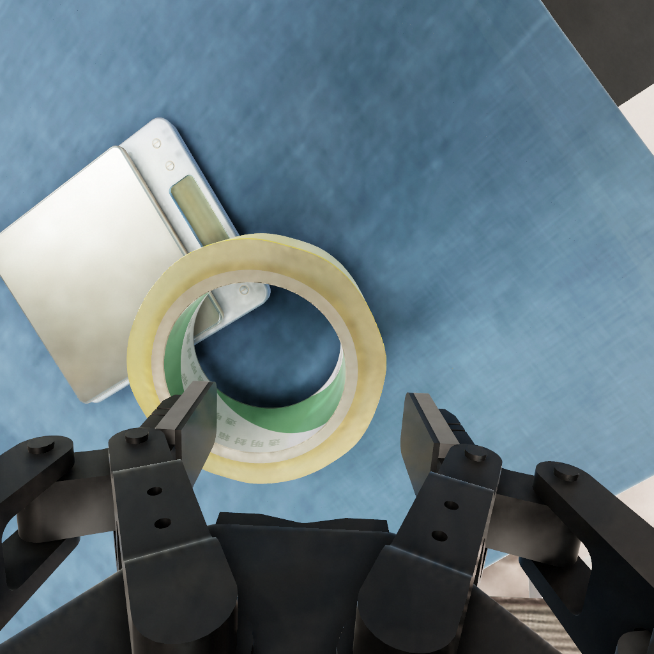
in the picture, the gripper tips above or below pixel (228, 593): above
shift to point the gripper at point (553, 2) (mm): right: 201 and up: 240
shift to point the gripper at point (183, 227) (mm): left: 65 and up: 58
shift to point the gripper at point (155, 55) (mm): left: 78 and up: 141
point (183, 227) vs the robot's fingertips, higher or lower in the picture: higher
